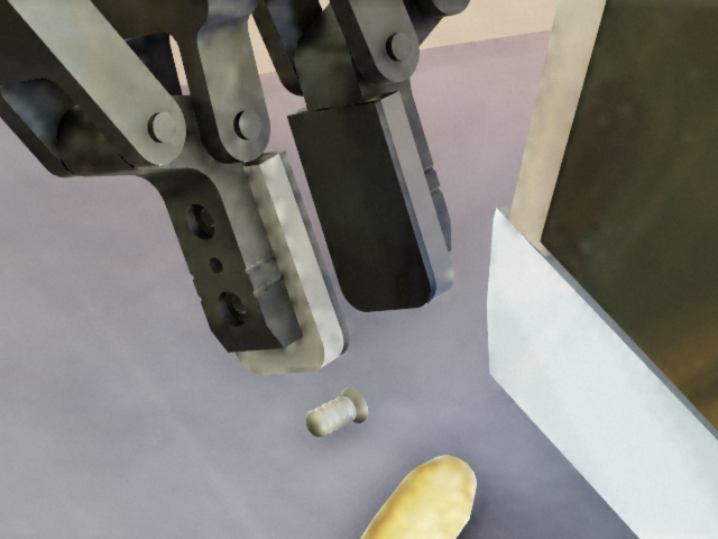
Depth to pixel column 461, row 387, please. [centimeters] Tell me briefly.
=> Somewhere near 63.6 centimeters.
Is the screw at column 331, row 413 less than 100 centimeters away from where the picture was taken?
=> Yep.
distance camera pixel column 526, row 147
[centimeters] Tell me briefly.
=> Approximately 56.3 centimeters.
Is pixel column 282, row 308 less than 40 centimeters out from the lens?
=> Nope.
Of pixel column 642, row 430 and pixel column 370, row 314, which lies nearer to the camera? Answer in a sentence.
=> Pixel column 642, row 430 is in front.
